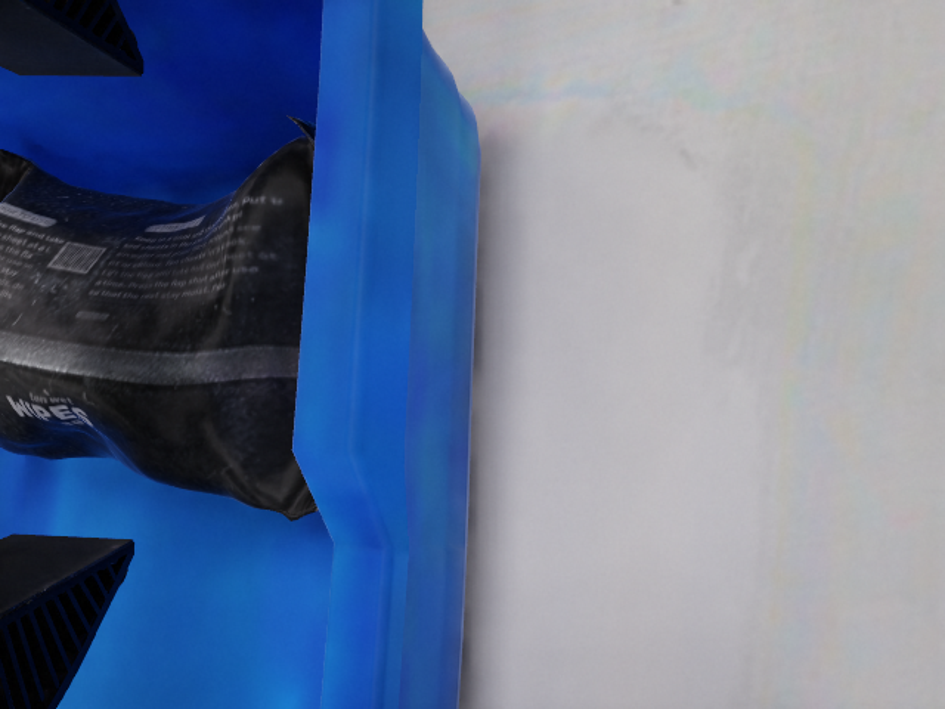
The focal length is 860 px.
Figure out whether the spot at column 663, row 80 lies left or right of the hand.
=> Right.
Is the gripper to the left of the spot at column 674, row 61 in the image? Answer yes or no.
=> Yes.
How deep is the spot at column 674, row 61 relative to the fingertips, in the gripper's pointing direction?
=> About 0.7 centimetres.
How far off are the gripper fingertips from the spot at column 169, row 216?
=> About 4.2 centimetres.
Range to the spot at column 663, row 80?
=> About 18.8 centimetres.
